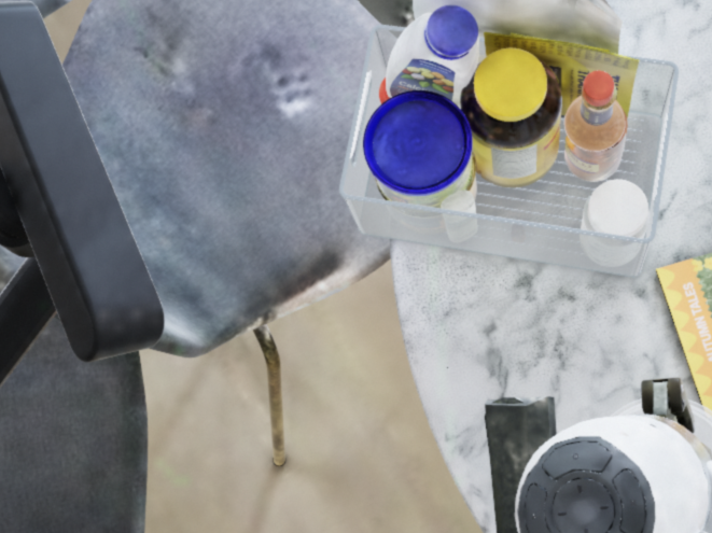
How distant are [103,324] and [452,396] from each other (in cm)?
63.2

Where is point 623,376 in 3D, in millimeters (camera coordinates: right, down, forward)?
(225, 92, 1129)

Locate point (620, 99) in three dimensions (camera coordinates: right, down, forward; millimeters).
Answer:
(220, -138, 1109)

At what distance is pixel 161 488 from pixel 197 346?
0.600 m

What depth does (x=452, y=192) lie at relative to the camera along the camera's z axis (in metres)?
1.087

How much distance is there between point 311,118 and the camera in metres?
1.543

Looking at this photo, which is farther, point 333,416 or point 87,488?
point 333,416

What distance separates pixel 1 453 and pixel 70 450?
0.260 feet

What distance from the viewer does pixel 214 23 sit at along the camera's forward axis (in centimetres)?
157.8

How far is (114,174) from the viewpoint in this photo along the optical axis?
5.135ft

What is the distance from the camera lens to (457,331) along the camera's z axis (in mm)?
1154

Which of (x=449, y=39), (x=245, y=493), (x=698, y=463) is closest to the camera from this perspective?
(x=698, y=463)

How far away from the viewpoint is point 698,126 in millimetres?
1169

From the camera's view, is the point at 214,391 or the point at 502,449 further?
the point at 214,391

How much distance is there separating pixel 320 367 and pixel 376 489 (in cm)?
18.9

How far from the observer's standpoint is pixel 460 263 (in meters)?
1.167

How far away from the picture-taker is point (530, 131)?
104.7 cm

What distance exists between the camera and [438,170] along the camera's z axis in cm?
105.8

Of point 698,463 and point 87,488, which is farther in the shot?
point 87,488

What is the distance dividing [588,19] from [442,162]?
15.7 centimetres

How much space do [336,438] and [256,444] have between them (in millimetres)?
114

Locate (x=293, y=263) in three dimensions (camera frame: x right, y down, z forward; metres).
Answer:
(-0.070, -0.004, 1.504)

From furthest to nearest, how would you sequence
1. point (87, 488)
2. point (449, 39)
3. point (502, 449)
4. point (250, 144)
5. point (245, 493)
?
1. point (245, 493)
2. point (250, 144)
3. point (87, 488)
4. point (449, 39)
5. point (502, 449)
